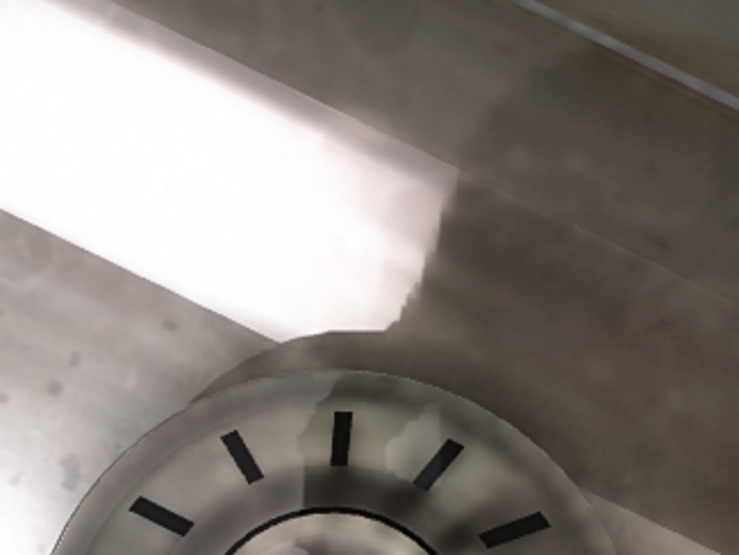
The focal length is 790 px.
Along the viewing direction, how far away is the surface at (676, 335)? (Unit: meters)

0.107 m

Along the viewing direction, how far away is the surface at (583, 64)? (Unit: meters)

0.106 m

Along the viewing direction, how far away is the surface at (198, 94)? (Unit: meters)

0.103 m

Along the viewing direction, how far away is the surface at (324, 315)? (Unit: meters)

0.110 m

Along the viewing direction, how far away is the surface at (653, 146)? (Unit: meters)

0.106 m

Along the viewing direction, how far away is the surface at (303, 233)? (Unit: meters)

0.107 m

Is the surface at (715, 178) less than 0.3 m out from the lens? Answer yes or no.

yes

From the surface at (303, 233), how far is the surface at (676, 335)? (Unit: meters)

0.051 m

